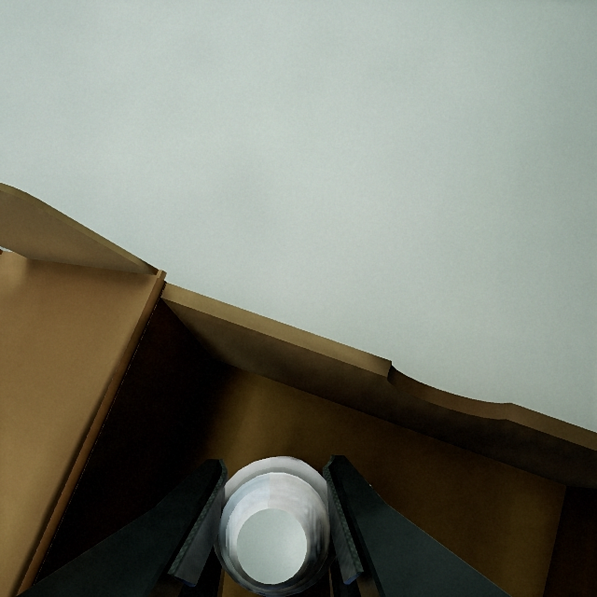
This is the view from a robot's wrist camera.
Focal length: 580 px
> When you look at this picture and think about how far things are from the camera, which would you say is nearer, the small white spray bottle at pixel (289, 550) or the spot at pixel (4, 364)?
small white spray bottle at pixel (289, 550)
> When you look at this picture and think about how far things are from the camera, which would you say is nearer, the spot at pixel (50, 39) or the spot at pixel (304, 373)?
spot at pixel (304, 373)
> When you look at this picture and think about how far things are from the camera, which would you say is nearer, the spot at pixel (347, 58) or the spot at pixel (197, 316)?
spot at pixel (197, 316)
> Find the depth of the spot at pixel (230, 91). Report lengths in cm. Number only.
26.3
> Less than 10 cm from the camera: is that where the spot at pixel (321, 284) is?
no
